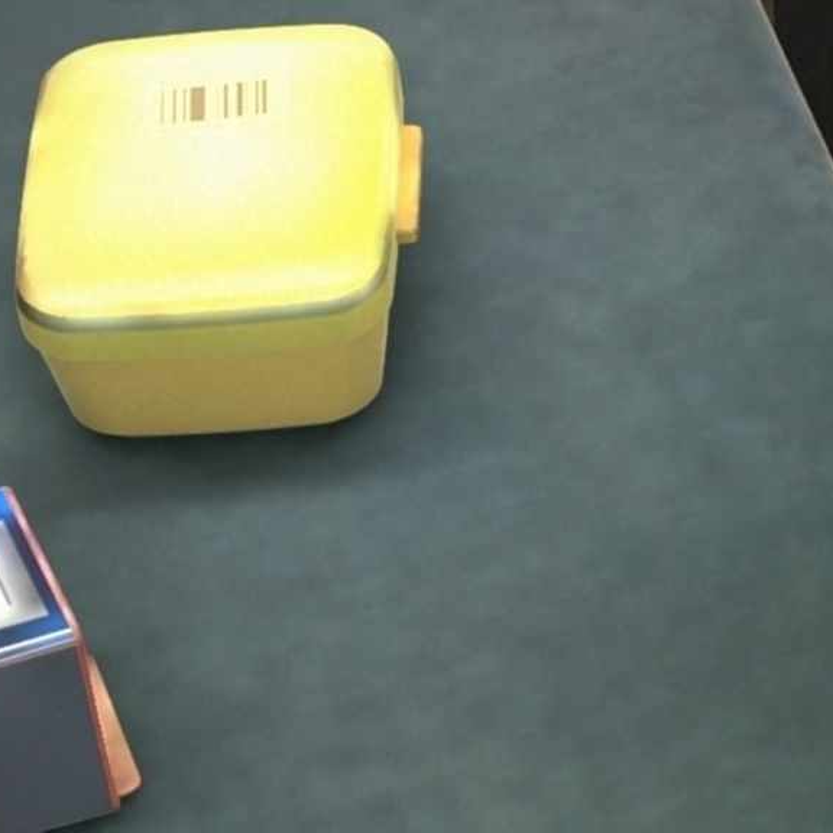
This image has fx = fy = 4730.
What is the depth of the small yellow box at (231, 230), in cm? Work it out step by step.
Physical span ≈ 8.2 cm
Edges: (18, 241), (419, 221)
Apparent span = √((419 − 18)² + (241 − 221)²) = 401 px
Distance from the camera = focal length × physical span / apparent span = 4730 × 8.2 / 401 = 96.7 cm
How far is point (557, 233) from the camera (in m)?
1.02
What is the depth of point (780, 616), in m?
0.93
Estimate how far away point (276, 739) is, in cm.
91.4
